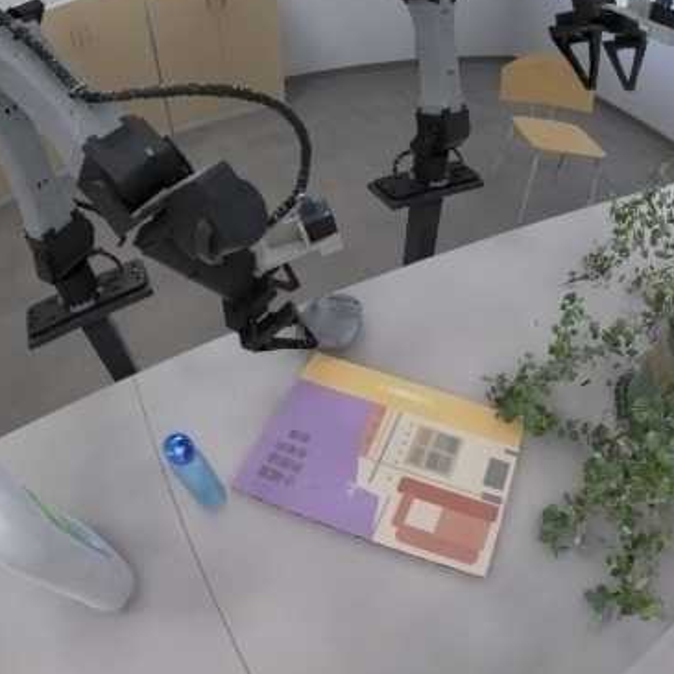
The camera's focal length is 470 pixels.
Prompt: The small blue bottle at 207,482 and the white bottle at 80,562: which one is nearer to the camera? Tell me briefly.
Response: The white bottle is nearer the lens.

Prompt: How far off is the chair at 530,82 from whoever took this picture? [millimeters] Tell me briefly.
Response: 1814 millimetres or so.

Prompt: What depth would a depth sensor at the camera report for pixel 71,512? [millimeters] Tell me briefly.
Response: Somewhere near 426 millimetres.

Prompt: How much is the distance from the white bottle at 80,562 to the small blue bottle at 207,482? [millimeters] Tell me briefly.
Response: ~135 millimetres

Prompt: Checking: how far is pixel 510,510 from my camera right now? [millimeters] Tell me briefly.
Response: Around 426 millimetres.

Prompt: the depth at pixel 303,490? [millimeters] Tell me briefly.
Response: Looks like 440 millimetres.

Prompt: Checking: how far is pixel 191,597 from my camera right now? [millimeters] Tell me briefly.
Response: I'd say 374 millimetres.

Prompt: Which one is less deep in the scene, pixel 532,667 or pixel 453,499? Tell me briefly.
Response: The closer one is pixel 532,667.

